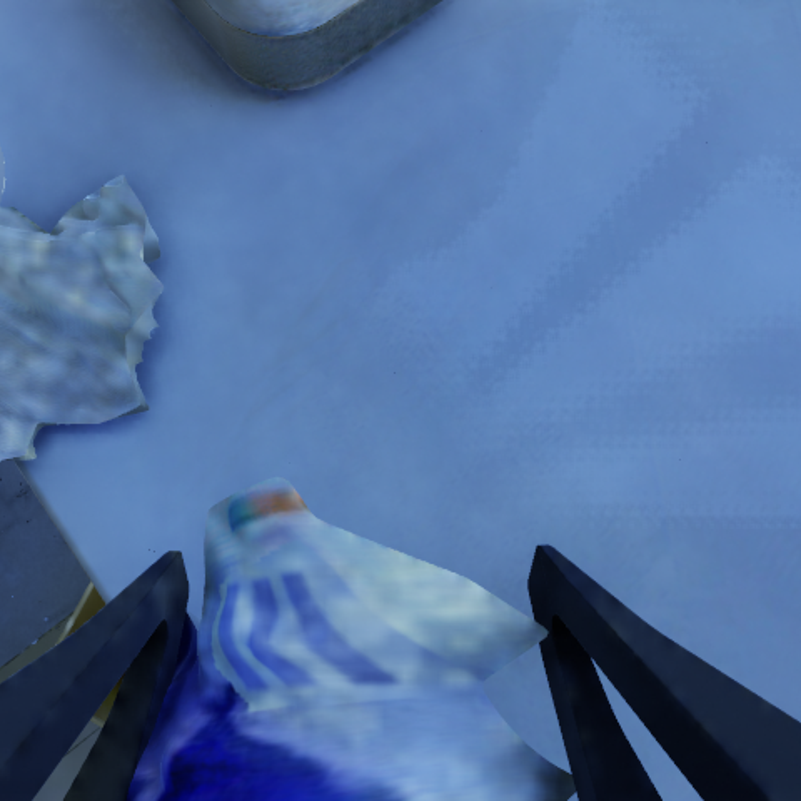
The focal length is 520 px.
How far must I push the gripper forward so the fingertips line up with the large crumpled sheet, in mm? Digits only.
77
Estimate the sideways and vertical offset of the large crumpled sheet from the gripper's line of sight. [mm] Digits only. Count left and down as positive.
116, -20
